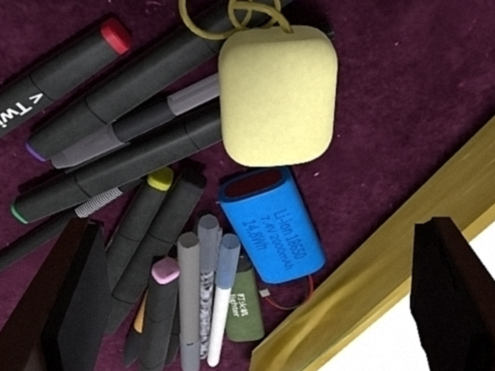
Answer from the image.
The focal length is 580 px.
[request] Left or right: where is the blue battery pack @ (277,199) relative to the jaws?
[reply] Right.
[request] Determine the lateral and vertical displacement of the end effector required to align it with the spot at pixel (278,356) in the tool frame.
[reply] Right: 1.7 cm, then down: 18.5 cm.
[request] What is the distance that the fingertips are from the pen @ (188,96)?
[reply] 12.2 cm.
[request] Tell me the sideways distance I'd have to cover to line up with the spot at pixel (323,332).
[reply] Right: 4.0 cm.
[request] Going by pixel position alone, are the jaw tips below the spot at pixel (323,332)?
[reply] No.
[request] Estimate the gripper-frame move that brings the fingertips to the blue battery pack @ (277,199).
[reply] Right: 1.2 cm, then down: 5.8 cm, then forward: 12.2 cm.
